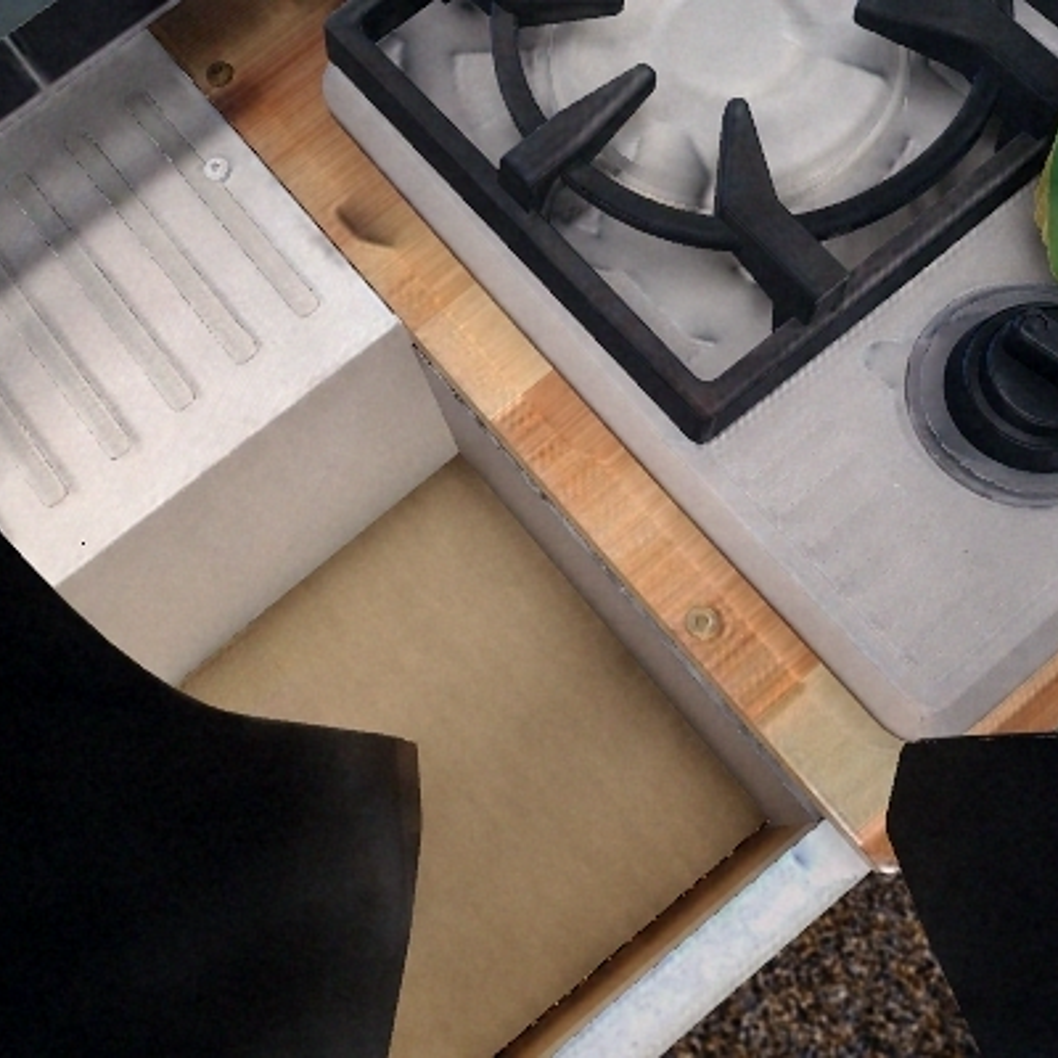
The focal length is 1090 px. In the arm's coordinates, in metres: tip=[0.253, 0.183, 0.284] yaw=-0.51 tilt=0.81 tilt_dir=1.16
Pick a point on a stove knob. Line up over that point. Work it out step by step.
Stove knob: pixel (1006, 382)
Spot straight below the gripper: (642, 818)
Offset right in the image ~ 0.072 m
Offset up in the image ~ 0.079 m
Image right, in the arm's axes = (cos(yaw), sin(yaw)) = (cos(-0.51), sin(-0.51)) = (0.873, -0.488)
Image up, in the arm's axes = (-sin(yaw), cos(yaw)) = (0.488, 0.873)
Move = offset right * image right + offset up * image up = 0.072 * (0.873, -0.488) + 0.079 * (0.488, 0.873) = (0.101, 0.034) m
Target = tip + move = (0.253, 0.183) + (0.101, 0.034) = (0.354, 0.217) m
Length of the move = sqrt(0.101**2 + 0.034**2) = 0.107 m
Lined up before moving (within 0.02 m)? 0.107 >= 0.02, so no
